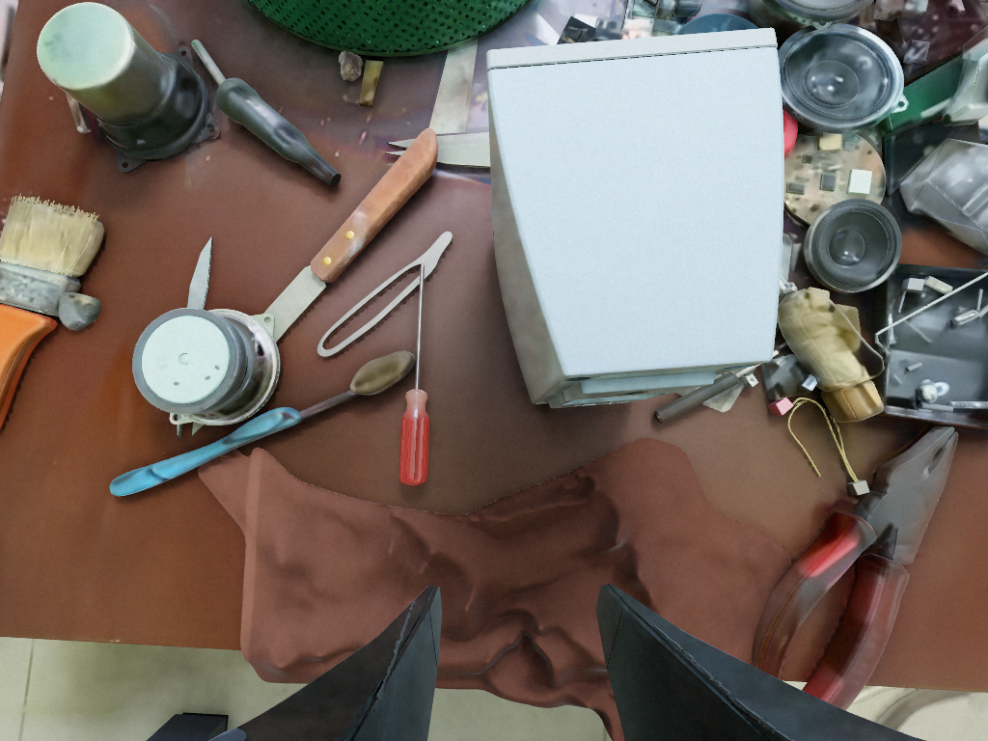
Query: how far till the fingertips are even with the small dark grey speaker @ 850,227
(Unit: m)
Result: About 0.226 m.
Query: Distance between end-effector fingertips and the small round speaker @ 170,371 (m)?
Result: About 0.246 m.
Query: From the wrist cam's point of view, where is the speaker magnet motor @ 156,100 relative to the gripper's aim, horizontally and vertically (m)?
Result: Left by 0.221 m / up by 0.108 m.
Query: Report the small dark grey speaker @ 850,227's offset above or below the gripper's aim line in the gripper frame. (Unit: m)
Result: Up by 0.037 m.
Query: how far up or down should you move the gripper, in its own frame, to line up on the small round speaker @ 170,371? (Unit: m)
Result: Down by 0.027 m.
